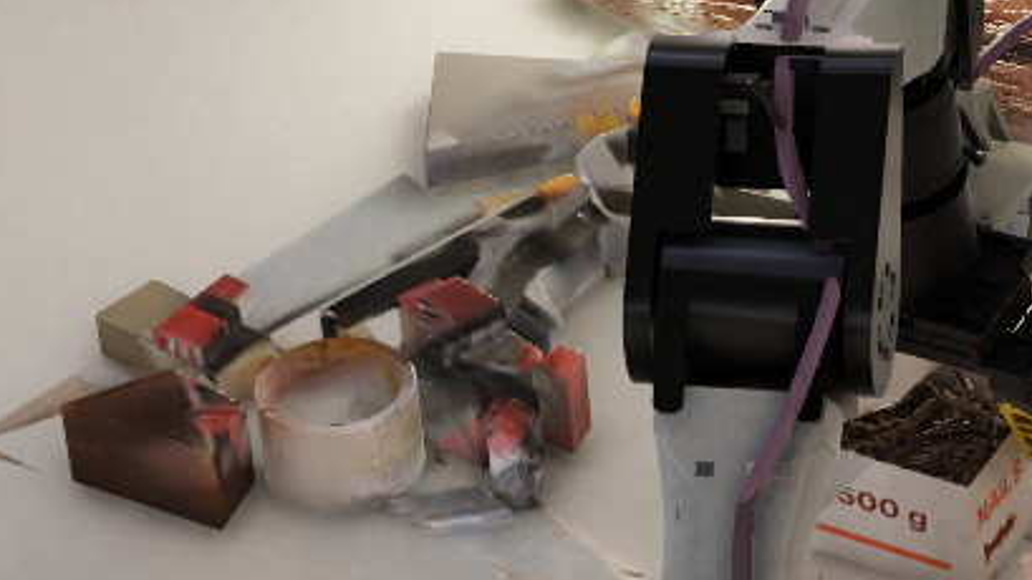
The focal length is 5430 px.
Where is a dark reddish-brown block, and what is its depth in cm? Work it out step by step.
Position in the image: (152, 424)
Opposite edges: (60, 403), (254, 470)
Size in the image = sqrt((254 - 60)**2 + (470 - 403)**2) = 205 px
True size ~ 9.1 cm
Depth = focal length * true size / size in the image = 5430 * 9.1 / 205 = 241.0 cm
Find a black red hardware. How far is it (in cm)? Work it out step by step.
Position in the image: (508, 402)
Opposite edges: (421, 345), (577, 446)
Size in the image = sqrt((577 - 421)**2 + (446 - 345)**2) = 186 px
True size ~ 8.7 cm
Depth = focal length * true size / size in the image = 5430 * 8.7 / 186 = 254.0 cm
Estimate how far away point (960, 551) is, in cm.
229.6
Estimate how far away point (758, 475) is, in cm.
190.8
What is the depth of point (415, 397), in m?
2.389
